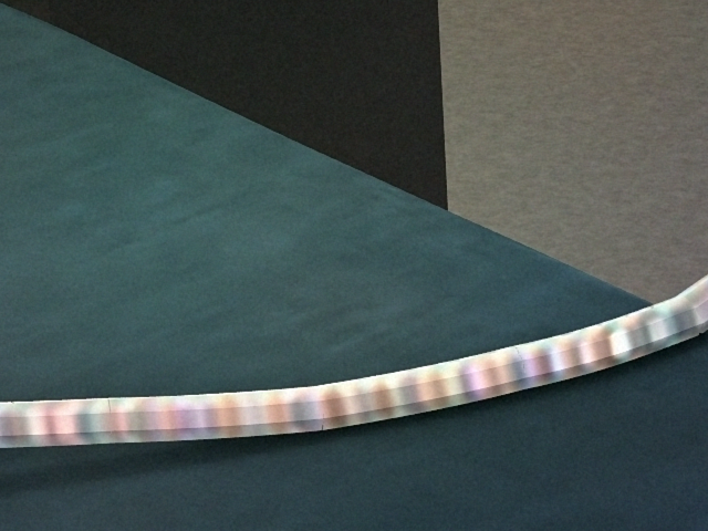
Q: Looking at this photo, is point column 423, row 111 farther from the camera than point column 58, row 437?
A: Yes.
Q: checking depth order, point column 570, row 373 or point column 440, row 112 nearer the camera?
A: Point column 570, row 373.
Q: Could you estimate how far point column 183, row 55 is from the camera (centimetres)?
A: 100 cm.
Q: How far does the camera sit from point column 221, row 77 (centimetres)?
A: 101 cm.
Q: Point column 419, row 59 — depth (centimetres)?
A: 106 cm.
